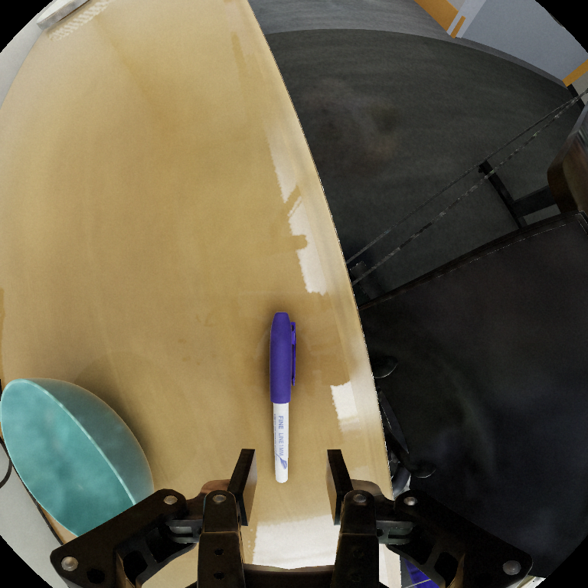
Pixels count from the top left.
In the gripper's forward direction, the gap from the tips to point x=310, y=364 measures 7 cm.
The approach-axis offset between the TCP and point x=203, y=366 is 6 cm.
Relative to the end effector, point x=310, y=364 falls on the right.
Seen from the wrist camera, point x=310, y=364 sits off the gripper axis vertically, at 4 cm up.
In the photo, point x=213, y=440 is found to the left of the gripper.
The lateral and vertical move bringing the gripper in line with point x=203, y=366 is 7 cm to the left and 4 cm up.
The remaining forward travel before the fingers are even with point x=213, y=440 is 6 cm.
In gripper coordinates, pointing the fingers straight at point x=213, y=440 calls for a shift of 6 cm to the left and 3 cm down.
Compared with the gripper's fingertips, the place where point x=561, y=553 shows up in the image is lower.
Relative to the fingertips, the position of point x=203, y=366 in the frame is higher.
